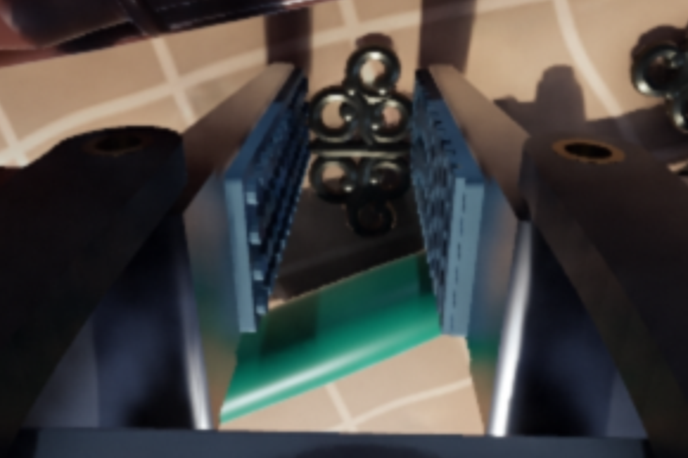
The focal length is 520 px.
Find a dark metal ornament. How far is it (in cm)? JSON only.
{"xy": [368, 186], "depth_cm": 11.9}
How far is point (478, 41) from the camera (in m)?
0.11
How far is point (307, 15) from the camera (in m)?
0.11
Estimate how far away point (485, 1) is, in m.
0.11
